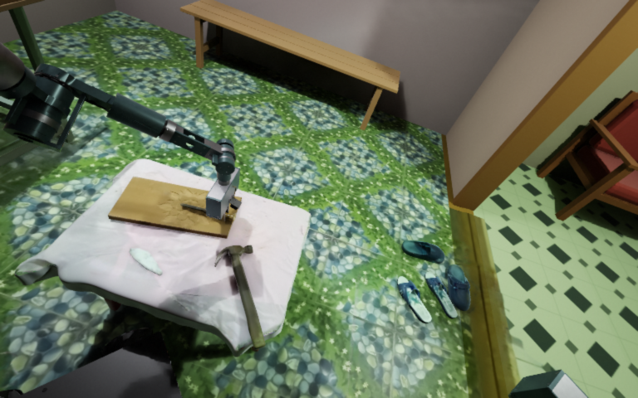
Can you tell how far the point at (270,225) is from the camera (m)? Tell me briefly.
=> About 1.05 meters.
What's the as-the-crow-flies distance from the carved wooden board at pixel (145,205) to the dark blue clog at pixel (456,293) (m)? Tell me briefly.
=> roughly 1.51 meters
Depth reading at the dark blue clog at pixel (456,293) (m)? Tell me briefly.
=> I'd say 1.57 meters.
